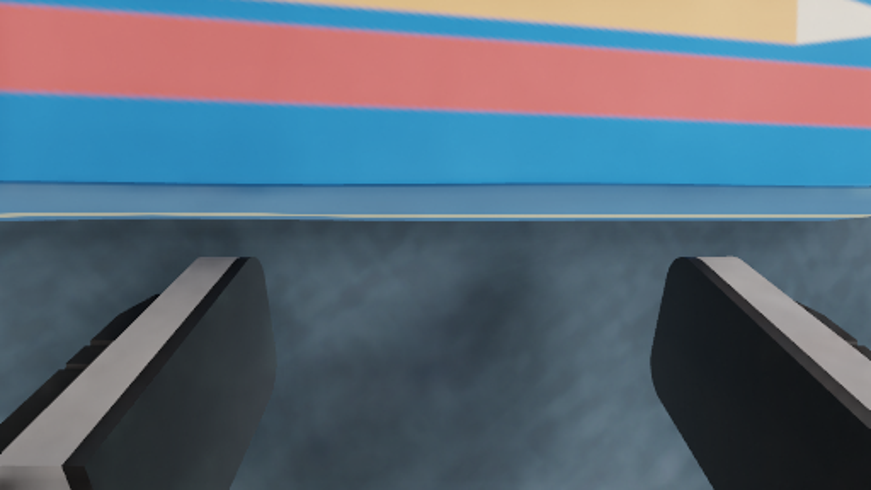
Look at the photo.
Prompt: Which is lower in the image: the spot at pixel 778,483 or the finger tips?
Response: The spot at pixel 778,483.

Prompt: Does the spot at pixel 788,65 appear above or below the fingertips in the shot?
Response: Above.

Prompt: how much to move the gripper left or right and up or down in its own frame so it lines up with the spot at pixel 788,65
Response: Right: 1.5 inches and up: 1.3 inches.

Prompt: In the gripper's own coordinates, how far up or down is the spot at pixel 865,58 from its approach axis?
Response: Up: 1.3 inches.

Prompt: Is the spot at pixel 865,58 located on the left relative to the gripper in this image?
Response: No.

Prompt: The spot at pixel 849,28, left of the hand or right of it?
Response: Right.

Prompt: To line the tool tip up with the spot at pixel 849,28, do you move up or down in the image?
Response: Up.

